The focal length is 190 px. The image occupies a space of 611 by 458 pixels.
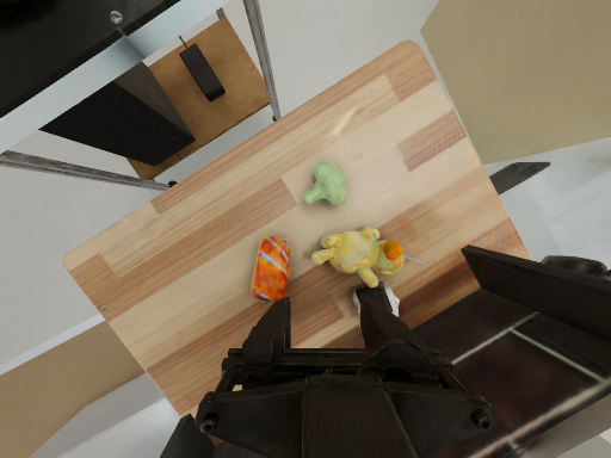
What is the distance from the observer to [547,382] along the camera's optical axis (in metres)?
0.112

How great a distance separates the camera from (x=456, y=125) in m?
0.178

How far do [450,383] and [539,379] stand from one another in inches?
3.99

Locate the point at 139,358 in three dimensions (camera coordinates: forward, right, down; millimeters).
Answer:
(189, -167, 130)

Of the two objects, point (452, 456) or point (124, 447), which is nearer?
point (452, 456)

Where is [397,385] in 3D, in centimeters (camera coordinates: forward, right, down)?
(6.5, 3.2, 5.4)

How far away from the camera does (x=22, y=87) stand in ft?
0.489

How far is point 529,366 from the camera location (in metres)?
0.122

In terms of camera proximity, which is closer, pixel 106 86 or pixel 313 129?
pixel 313 129

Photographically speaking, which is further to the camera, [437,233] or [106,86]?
[106,86]

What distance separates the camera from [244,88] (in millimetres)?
589

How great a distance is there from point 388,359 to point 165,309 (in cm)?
20.6

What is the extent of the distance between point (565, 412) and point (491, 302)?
0.087 metres

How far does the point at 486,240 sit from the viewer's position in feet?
0.619

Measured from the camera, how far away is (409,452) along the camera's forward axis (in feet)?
0.148

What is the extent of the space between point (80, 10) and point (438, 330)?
15.74 inches

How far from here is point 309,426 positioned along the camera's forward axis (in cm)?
5.1
